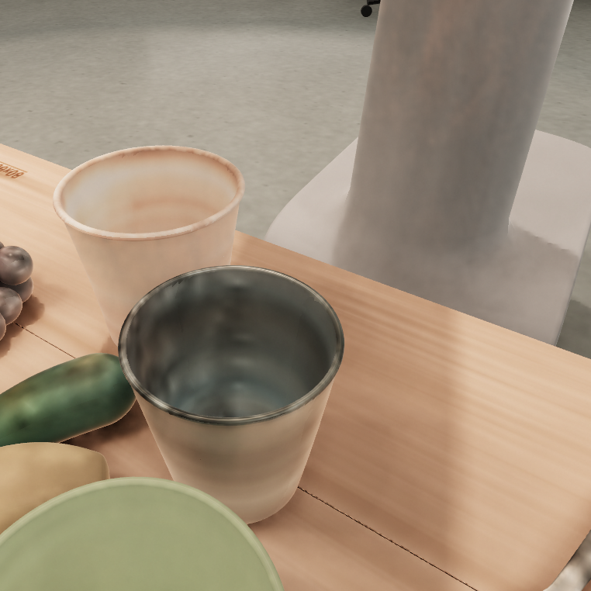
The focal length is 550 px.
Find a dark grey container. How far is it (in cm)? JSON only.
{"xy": [229, 437], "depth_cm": 16.7}
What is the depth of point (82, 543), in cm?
15.5
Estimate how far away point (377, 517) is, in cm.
22.1
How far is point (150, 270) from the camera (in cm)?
24.3
